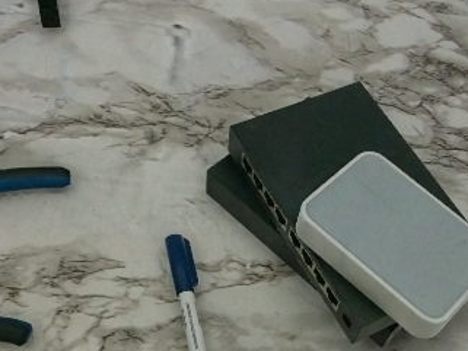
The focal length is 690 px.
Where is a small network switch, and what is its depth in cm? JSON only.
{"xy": [432, 281], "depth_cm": 37.8}
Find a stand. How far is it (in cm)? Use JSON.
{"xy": [47, 0], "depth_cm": 51.3}
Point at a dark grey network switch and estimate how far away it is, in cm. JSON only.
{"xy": [220, 176], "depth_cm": 45.0}
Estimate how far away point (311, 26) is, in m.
0.571
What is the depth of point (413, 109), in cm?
54.3
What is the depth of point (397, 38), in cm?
58.0
